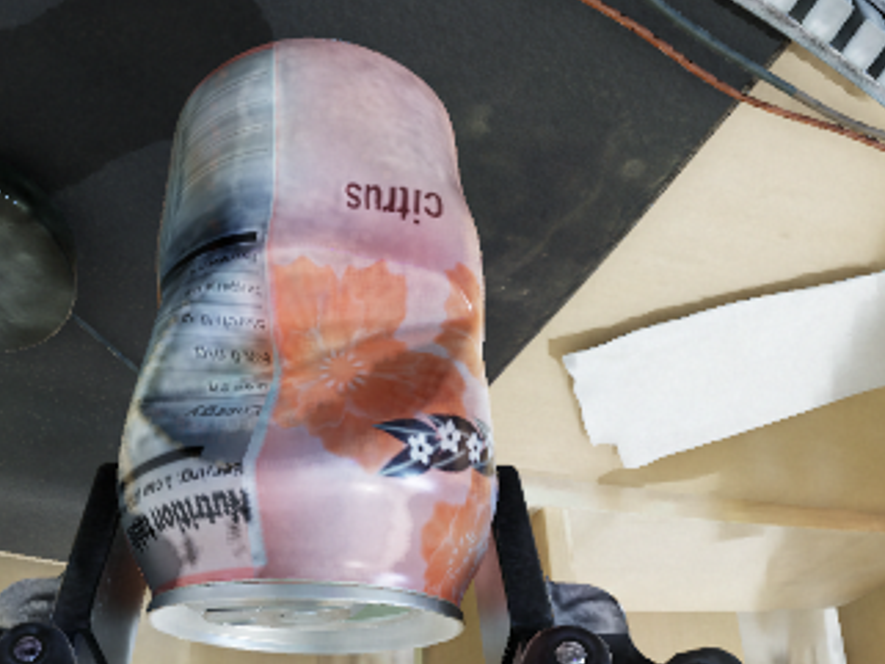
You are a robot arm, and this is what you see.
> Measure the width of the pink soda can @ (323,381) from the image.
A. 226 mm
B. 56 mm
C. 28 mm
D. 112 mm
B
> For the pink soda can @ (323,381) and the white folded paper @ (696,389), whose distance to the camera is larger?
A. the pink soda can
B. the white folded paper
B
> The white folded paper @ (696,389) and the pink soda can @ (323,381): distance?
A. 658 mm
B. 351 mm
C. 187 mm
B
> The length of the pink soda can @ (323,381) is what?
A. 124 mm
B. 178 mm
A
